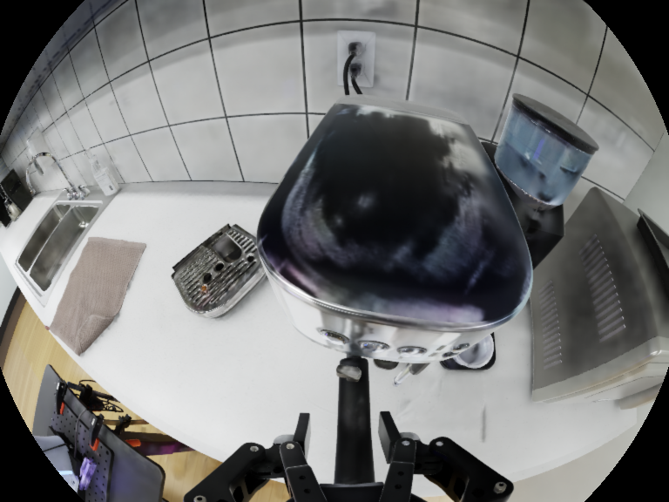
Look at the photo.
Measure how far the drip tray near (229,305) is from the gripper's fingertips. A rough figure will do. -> approximately 30 centimetres
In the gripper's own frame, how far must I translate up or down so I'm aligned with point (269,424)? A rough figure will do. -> down: 12 centimetres
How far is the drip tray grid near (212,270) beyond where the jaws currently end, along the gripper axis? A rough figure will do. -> approximately 25 centimetres
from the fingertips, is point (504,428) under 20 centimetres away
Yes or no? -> no
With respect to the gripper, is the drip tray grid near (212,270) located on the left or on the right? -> left
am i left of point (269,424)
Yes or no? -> no
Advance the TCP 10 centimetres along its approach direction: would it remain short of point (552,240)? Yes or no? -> no
